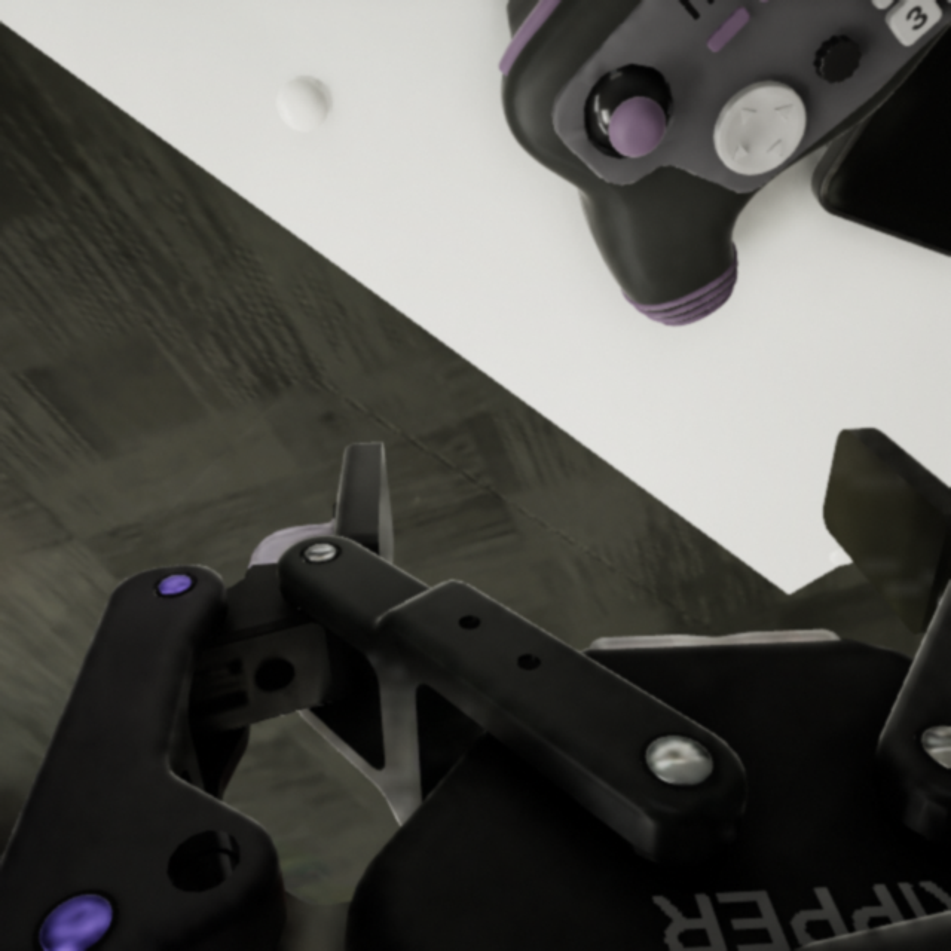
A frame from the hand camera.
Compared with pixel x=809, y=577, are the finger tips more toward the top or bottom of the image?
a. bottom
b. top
b.
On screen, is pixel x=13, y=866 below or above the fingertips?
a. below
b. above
a.
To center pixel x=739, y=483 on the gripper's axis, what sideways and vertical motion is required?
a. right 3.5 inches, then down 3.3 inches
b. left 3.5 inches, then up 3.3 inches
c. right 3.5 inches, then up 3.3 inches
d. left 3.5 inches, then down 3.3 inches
a.
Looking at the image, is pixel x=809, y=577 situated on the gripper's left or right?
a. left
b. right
b.
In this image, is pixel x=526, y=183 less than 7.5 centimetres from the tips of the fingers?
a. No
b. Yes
a.
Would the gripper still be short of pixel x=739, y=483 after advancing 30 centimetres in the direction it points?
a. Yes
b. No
b.
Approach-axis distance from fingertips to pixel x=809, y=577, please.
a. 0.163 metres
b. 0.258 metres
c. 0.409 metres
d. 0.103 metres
a.
